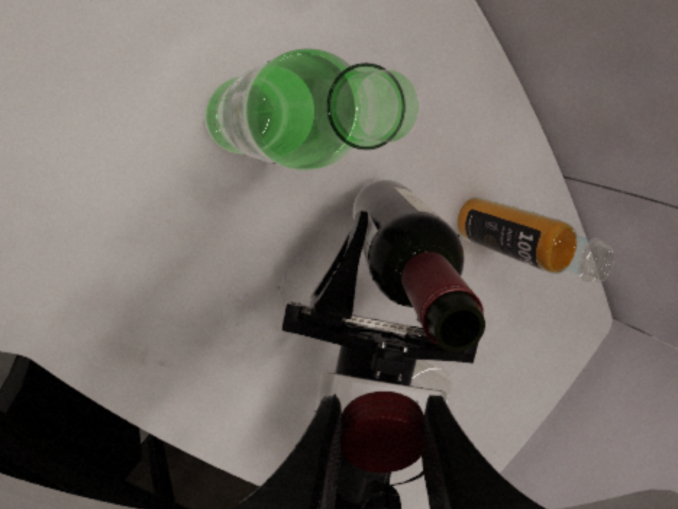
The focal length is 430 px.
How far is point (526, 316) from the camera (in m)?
0.621
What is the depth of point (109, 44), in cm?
26.4
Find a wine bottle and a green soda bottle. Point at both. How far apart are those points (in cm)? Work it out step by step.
Wine bottle: at (430, 263), depth ≈ 22.7 cm
Green soda bottle: at (291, 113), depth ≈ 16.9 cm
Difference across the image ≈ 8.8 cm
Depth difference = 22.7 − 16.9 = 5.8 cm
Straight-line distance = √(difference across the image² + depth difference²) = √(8.8² + 5.8²) = 10.5 cm
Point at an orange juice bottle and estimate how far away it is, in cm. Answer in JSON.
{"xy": [516, 241], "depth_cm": 41.4}
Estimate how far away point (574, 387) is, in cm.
77.4
